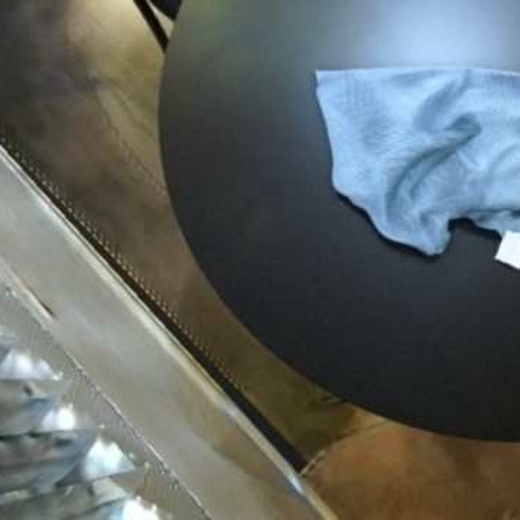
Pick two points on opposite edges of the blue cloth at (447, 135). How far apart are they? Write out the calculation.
Real size ≈ 28.7 cm
Opposite edges: (432, 253), (457, 66)
Size in the image = √((457 - 432)² + (253 - 66)²) = 189 px
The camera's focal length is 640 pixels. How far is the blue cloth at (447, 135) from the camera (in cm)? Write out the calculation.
Distance = focal length · real size / size in the image = 640 · 28.7 / 189 = 97.2 cm
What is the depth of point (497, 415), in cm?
86.7
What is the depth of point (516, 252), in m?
0.903
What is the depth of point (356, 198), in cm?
94.4
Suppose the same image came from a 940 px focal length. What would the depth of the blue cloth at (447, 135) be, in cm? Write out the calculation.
Distance = focal length · real size / size in the image = 940 · 28.7 / 189 = 142.7 cm
